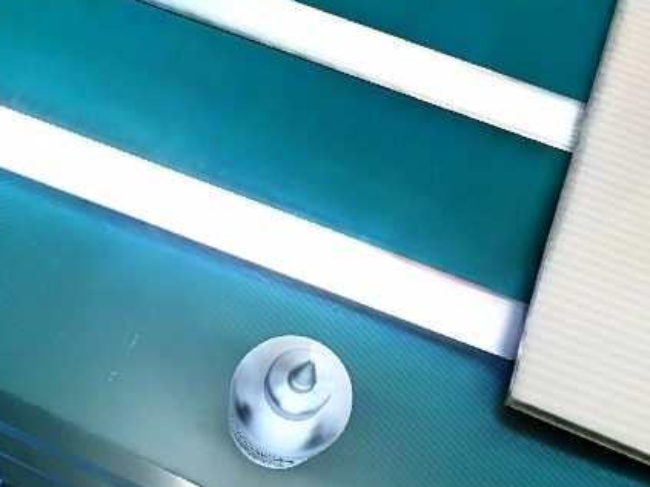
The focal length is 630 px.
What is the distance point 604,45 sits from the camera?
485mm

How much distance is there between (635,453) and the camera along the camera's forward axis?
0.361 meters

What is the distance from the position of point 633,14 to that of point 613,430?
0.303m

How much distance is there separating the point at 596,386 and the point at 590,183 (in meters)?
0.133

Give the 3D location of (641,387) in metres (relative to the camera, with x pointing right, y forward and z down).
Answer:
(0.183, 0.372, 0.086)

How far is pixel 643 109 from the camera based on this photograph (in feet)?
1.490

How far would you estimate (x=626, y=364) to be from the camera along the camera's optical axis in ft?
1.236

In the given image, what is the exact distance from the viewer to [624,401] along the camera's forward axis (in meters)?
0.367

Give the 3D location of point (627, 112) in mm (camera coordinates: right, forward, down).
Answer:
(202, 451, -85)

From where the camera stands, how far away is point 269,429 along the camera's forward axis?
0.816 feet

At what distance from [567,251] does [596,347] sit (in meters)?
0.062

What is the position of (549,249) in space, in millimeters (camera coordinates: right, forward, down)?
(137, 400, 6)

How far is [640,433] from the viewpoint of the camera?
1.184 feet

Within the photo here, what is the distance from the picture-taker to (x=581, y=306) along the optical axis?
388 millimetres

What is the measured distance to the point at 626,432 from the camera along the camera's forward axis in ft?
1.181
